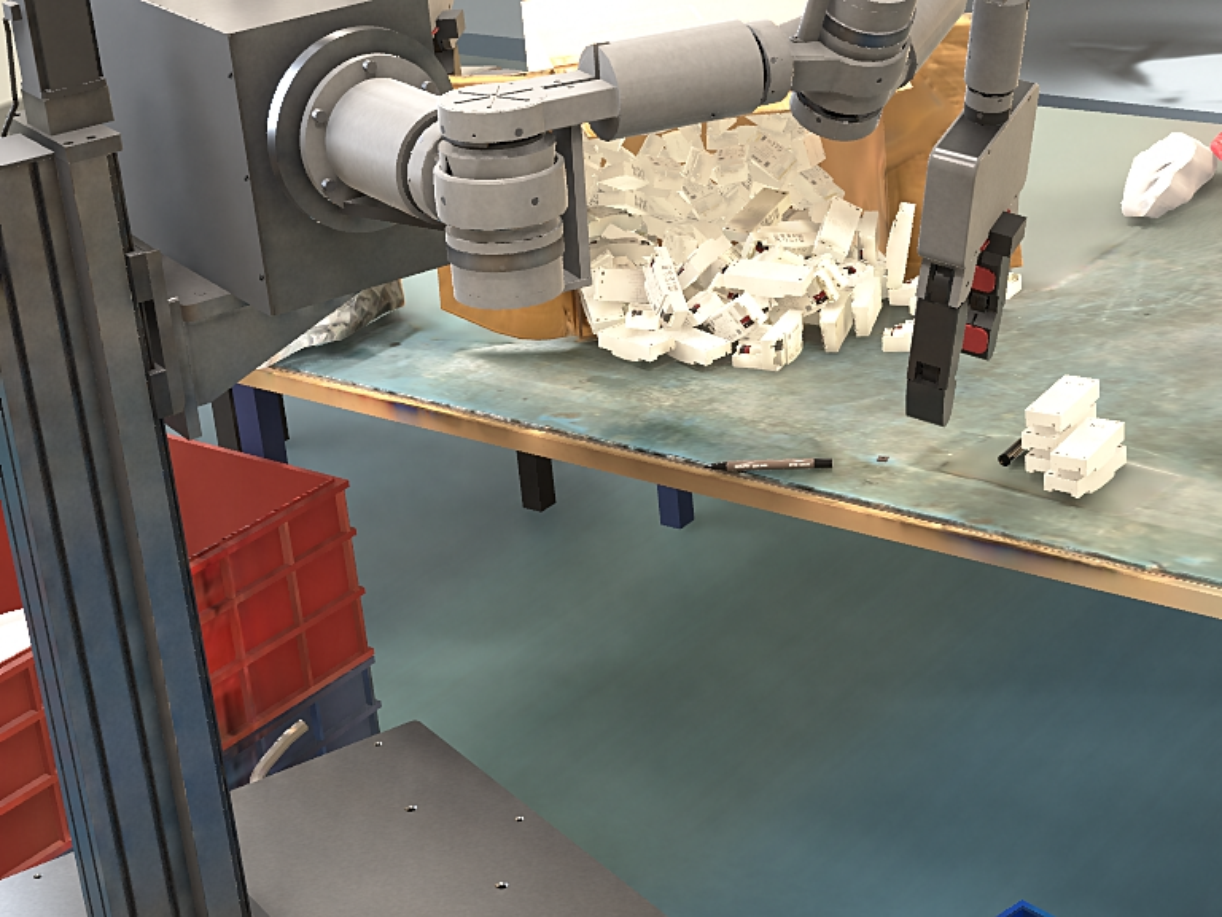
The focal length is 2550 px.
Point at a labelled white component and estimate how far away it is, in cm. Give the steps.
Position in the image: (1079, 454)
Opposite edges: (1072, 431), (1105, 464)
Span in pixels = sqrt((1105 - 1072)^2 + (464 - 431)^2) = 47 px
True span: about 4.5 cm
Depth = focal length * true span / span in pixels = 2550 * 4.5 / 47 = 244.1 cm
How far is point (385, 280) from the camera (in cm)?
215.7
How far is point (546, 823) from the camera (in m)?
2.61
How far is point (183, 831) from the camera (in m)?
2.35
